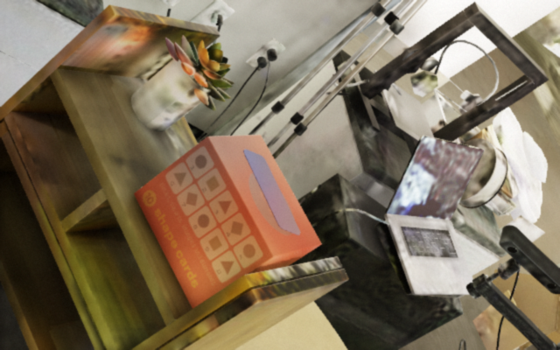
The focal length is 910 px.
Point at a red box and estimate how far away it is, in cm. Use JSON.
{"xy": [218, 207], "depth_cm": 83.0}
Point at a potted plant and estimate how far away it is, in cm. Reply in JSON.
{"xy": [197, 70], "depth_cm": 93.4}
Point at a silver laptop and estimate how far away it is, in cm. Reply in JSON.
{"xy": [408, 211], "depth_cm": 249.1}
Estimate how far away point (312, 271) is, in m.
0.877
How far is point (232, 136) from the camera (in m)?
0.865
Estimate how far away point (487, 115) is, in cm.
278.6
